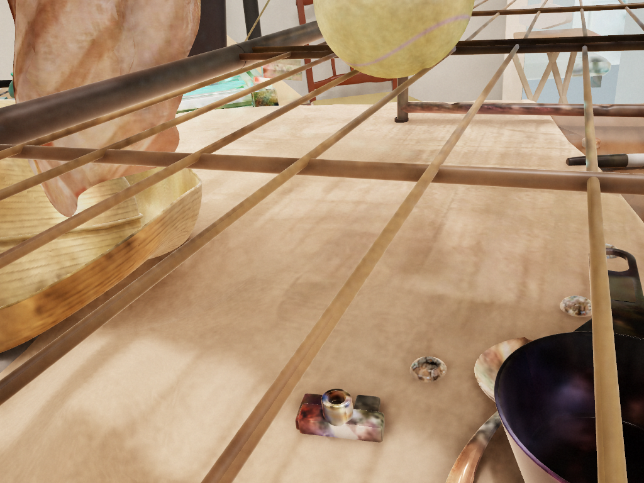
What's the distance from my viewpoint to the small mottled disc @ (425, 366)? Round it.
Answer: 0.28 m
What's the distance from my viewpoint to the curved utensil @ (461, 467)? Round it.
Answer: 0.22 m
What's the distance from my viewpoint to the dark metal rack @ (116, 99)? Round it.
Answer: 0.25 m
What's the distance from my viewpoint to pixel (22, 329)? Round it.
Answer: 0.31 m
